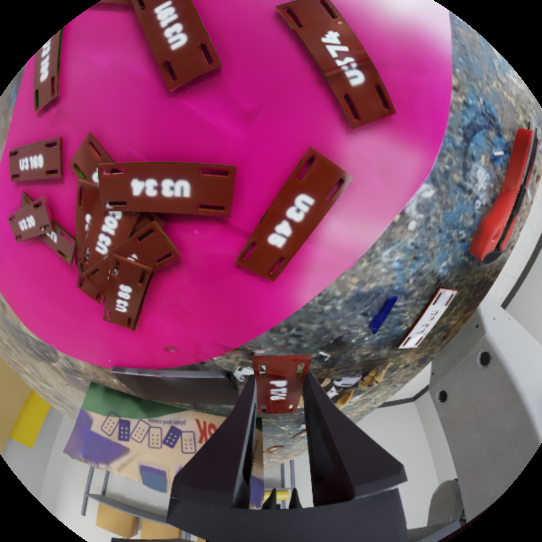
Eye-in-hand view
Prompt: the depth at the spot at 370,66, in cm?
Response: Around 7.0 cm.

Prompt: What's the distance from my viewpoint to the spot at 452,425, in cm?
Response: Depth: 23.7 cm.

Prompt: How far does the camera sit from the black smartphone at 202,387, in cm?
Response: Somewhere near 21.7 cm.

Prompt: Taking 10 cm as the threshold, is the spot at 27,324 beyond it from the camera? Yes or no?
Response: Yes

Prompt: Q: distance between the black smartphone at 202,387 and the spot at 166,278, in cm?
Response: Around 14.5 cm, point to point.

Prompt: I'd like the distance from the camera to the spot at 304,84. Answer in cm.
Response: Depth: 8.1 cm.

